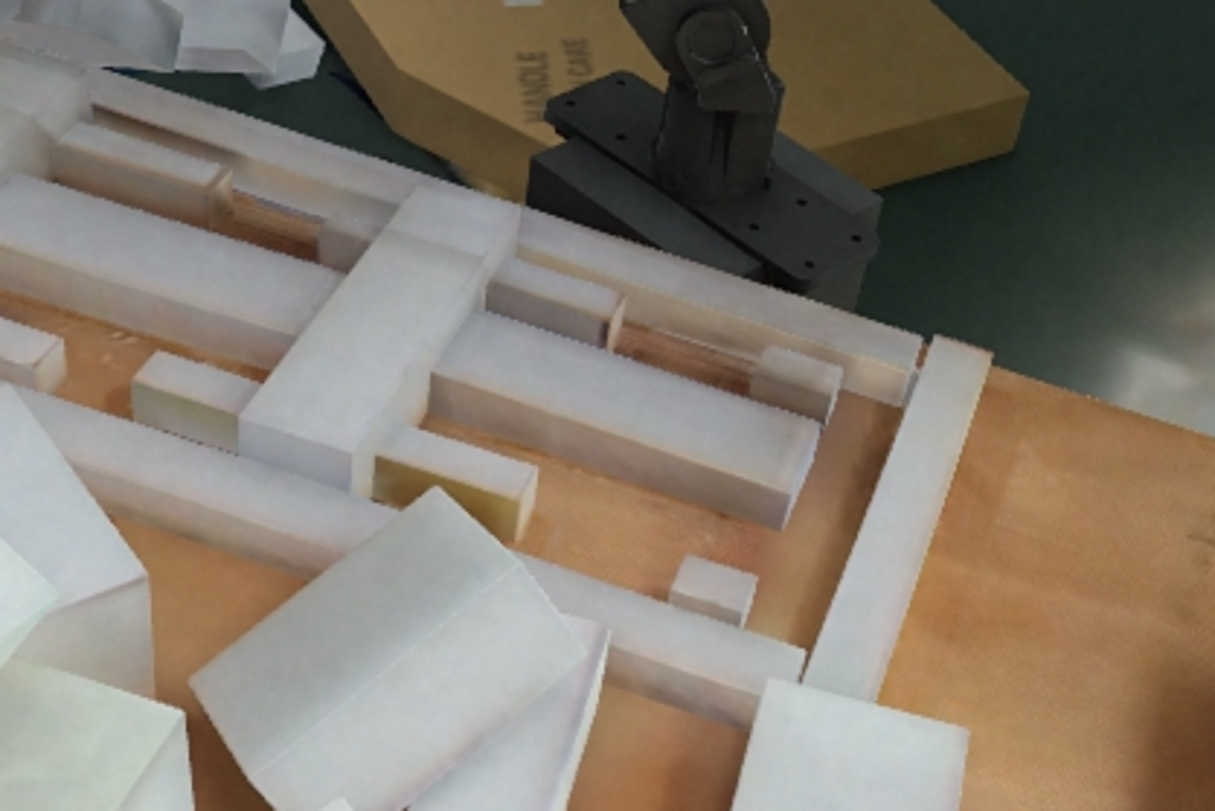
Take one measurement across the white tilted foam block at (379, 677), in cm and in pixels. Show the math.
Physical size: about 11.4 cm
Edge pixels: (248, 781), (522, 566)
Size in the image = sqrt((522 - 248)^2 + (781 - 566)^2) = 348 px
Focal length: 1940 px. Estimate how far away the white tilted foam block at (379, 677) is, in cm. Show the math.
Distance = focal length * physical size / size in the image = 1940 * 11.4 / 348 = 63.6 cm
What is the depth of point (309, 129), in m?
2.12
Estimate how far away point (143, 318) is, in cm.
88.3
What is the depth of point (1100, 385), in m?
2.08
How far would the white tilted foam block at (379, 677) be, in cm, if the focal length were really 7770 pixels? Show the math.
Distance = focal length * physical size / size in the image = 7770 * 11.4 / 348 = 254.5 cm
